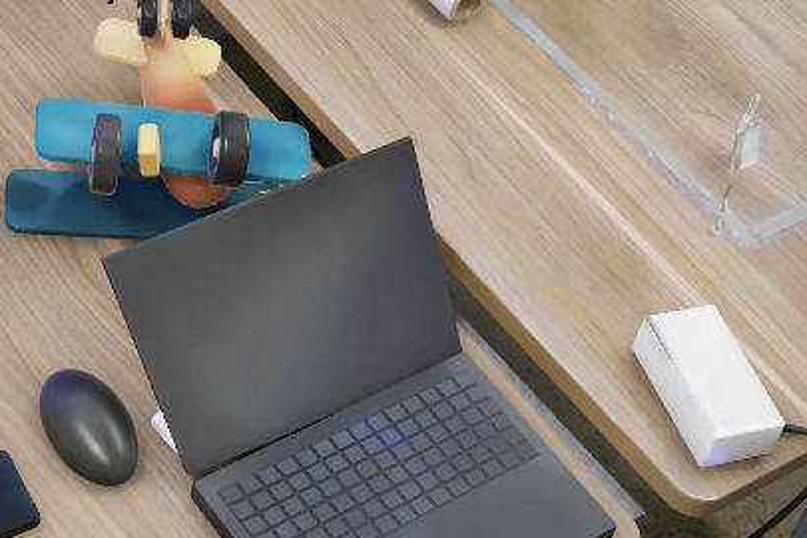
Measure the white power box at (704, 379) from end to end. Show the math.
Physical span ≈ 14.7 cm
Opposite edges: (667, 313), (749, 457)
Apparent span = √((749 - 667)² + (457 - 313)²) = 166 px
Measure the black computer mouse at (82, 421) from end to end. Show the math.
Physical span ≈ 11.3 cm
Opposite edges: (43, 382), (135, 474)
Apparent span = √((135 - 43)² + (474 - 382)²) = 130 px
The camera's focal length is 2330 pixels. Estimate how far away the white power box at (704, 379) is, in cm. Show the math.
Depth = focal length · physical span / apparent span = 2330 · 14.7 / 166 = 206.3 cm
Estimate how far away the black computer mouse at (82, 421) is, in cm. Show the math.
Depth = focal length · physical span / apparent span = 2330 · 11.3 / 130 = 202.5 cm
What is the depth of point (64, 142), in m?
2.036
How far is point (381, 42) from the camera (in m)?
2.292
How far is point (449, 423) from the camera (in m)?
2.003
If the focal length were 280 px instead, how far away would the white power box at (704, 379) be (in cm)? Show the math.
Depth = focal length · physical span / apparent span = 280 · 14.7 / 166 = 24.8 cm
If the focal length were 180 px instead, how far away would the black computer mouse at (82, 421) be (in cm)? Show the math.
Depth = focal length · physical span / apparent span = 180 · 11.3 / 130 = 15.6 cm
